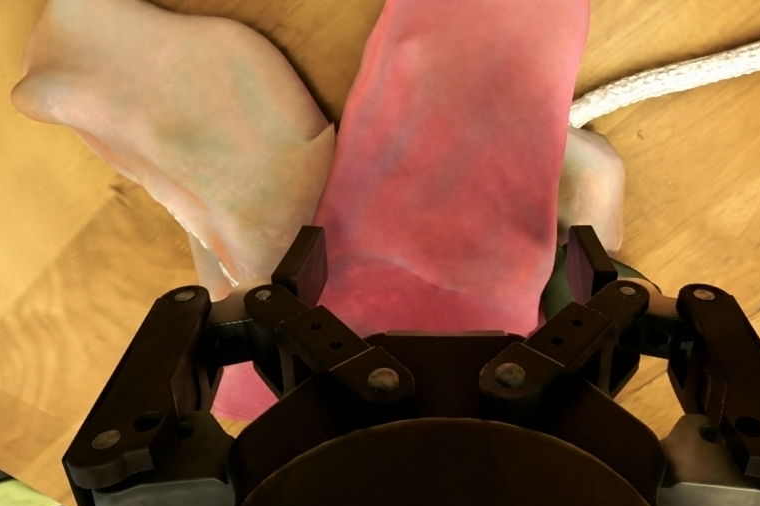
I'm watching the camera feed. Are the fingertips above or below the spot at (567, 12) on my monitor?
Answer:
below
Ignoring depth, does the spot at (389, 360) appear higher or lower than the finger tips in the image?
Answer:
lower
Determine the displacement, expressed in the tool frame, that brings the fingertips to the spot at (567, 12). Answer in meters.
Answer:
right: 0.045 meters / up: 0.075 meters / forward: 0.033 meters
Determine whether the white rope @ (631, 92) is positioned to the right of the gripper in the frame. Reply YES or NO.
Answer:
YES
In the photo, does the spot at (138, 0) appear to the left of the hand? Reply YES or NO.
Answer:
YES
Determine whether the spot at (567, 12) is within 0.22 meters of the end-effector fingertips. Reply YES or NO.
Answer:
YES
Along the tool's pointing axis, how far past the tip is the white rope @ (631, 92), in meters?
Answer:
0.076 meters
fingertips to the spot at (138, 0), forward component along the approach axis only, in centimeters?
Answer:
7.3 centimeters
